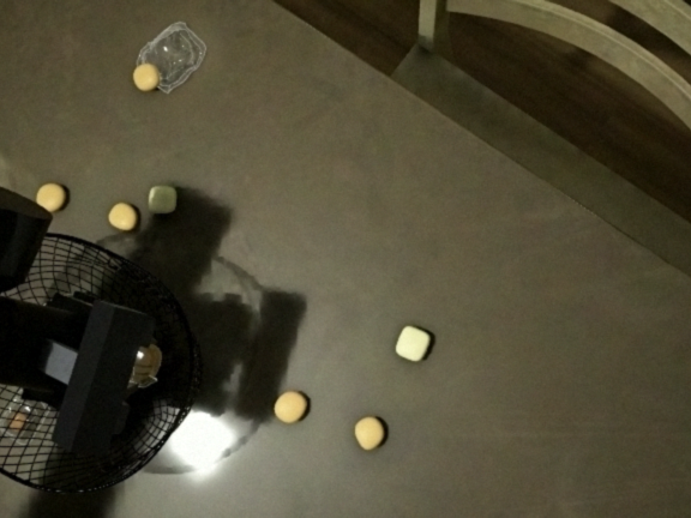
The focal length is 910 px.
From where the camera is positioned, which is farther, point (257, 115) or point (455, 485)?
point (257, 115)

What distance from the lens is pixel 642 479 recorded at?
67.8 centimetres

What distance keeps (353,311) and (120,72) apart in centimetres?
29.0

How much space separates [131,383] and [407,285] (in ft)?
0.751

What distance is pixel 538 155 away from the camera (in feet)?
3.336

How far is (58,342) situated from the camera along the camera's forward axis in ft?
1.961

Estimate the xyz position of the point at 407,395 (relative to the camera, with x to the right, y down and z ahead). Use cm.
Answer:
(4.8, 10.6, 71.2)

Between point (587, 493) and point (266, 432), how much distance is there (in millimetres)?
250

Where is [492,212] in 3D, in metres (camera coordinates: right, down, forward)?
(0.116, -0.037, 0.722)

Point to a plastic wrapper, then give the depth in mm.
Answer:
(168, 58), 772 mm

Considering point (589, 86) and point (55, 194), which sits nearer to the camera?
point (55, 194)

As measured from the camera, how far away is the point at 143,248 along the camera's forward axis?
0.762 m

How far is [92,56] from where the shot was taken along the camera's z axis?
79.3cm

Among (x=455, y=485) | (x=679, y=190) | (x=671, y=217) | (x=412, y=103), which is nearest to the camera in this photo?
(x=455, y=485)

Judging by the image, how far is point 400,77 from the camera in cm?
105.4

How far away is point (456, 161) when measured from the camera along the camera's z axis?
28.81 inches

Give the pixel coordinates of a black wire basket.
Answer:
(38, 487)

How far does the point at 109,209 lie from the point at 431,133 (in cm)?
27.6

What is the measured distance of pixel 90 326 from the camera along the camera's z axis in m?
0.564
